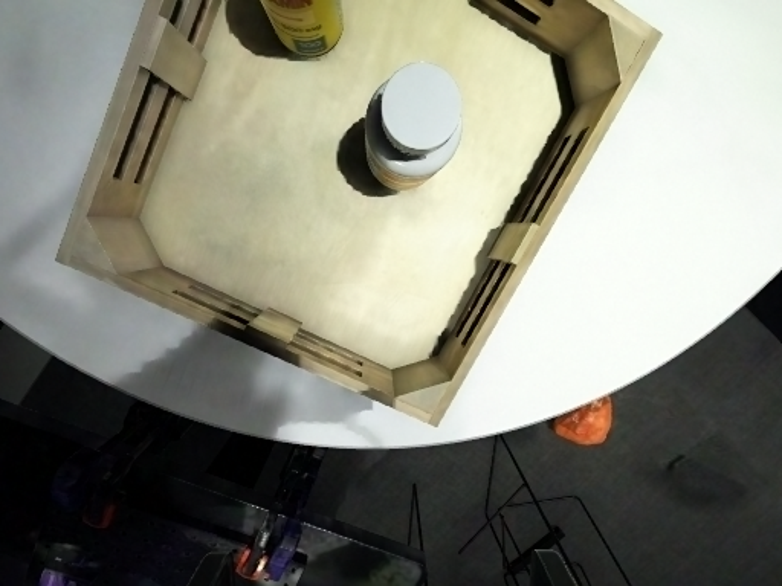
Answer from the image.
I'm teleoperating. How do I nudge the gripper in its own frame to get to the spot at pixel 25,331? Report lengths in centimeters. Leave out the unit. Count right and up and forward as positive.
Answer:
(-30.1, 2.2, 17.4)
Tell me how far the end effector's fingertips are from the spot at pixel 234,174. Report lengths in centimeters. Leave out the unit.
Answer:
25.9
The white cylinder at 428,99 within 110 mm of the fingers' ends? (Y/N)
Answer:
N
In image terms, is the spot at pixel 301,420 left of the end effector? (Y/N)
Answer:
Y
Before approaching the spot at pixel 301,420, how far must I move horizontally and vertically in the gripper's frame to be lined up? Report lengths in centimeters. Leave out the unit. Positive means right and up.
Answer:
(-8.0, -6.6)
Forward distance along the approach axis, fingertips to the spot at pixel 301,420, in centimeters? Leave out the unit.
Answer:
19.0
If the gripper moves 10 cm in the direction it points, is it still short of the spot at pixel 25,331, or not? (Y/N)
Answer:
Y
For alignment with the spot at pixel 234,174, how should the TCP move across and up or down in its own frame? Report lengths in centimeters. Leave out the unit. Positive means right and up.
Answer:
(-12.0, 14.8)
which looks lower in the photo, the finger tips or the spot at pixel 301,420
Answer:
the finger tips
